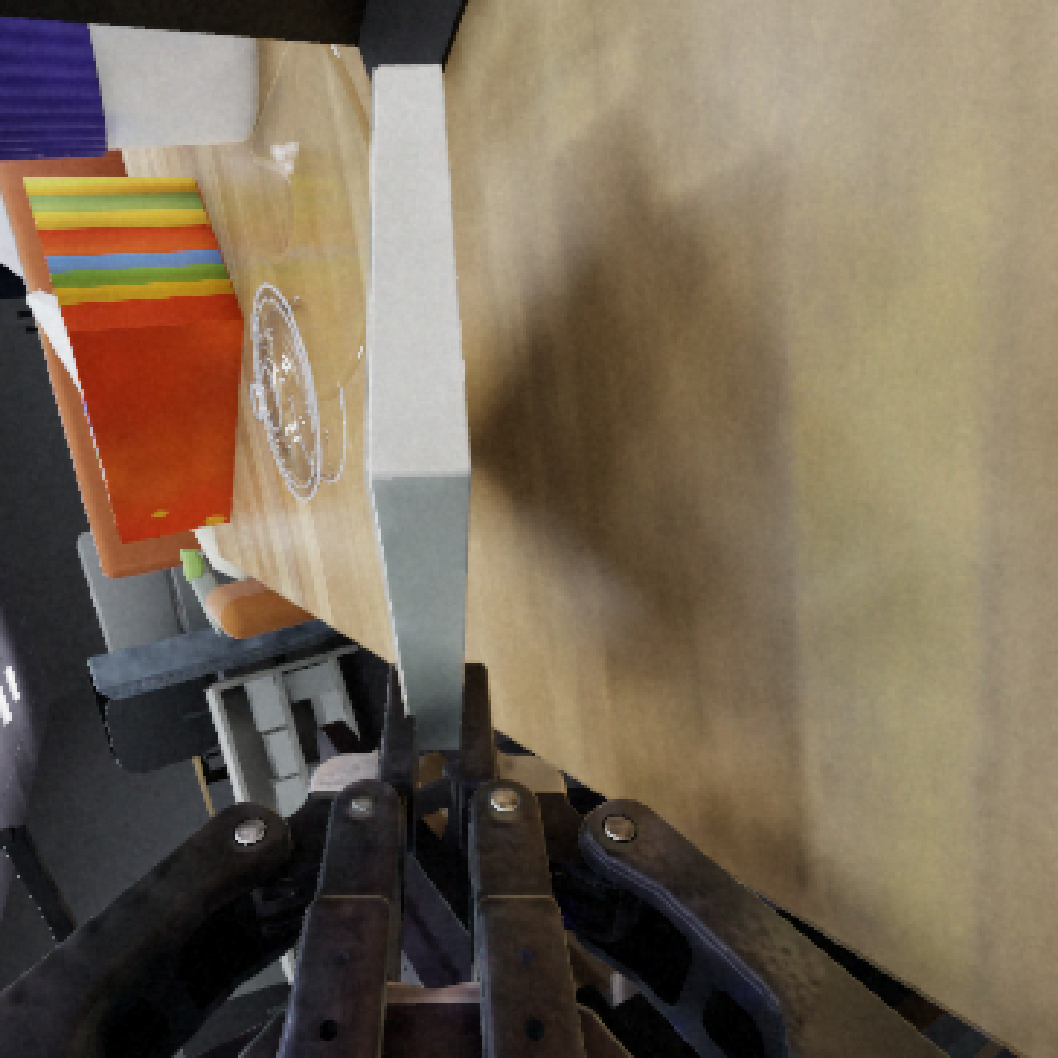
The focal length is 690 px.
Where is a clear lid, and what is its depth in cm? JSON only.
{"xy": [295, 396], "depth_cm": 29.2}
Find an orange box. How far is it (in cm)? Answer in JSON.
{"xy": [158, 321], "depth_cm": 38.3}
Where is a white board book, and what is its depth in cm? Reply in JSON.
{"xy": [408, 544], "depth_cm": 8.6}
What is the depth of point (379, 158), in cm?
10.2
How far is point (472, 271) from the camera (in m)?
0.18
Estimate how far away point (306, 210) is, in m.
0.27
